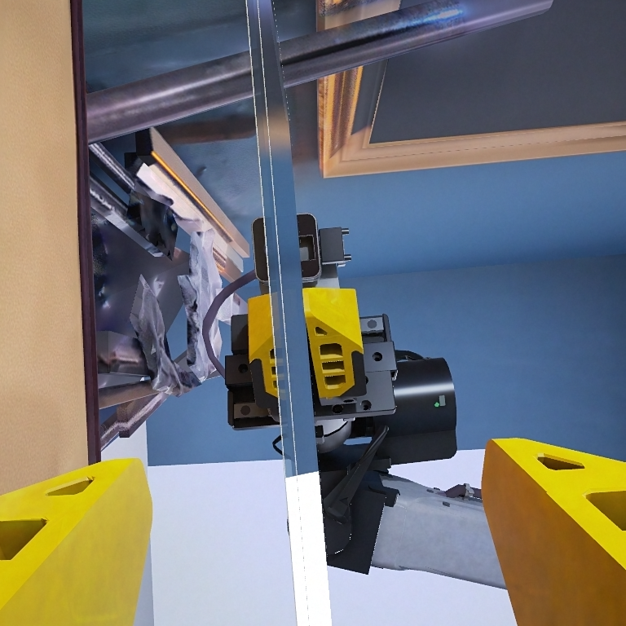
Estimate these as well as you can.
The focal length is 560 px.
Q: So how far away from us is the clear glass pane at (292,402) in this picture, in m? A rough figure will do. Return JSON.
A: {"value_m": 0.12}
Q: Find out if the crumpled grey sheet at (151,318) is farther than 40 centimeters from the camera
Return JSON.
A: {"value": true}
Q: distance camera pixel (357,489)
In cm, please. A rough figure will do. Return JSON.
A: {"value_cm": 39}
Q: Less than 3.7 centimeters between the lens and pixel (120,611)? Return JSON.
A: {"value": false}
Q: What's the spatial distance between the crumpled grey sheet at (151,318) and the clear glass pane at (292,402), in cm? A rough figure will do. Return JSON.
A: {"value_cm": 71}
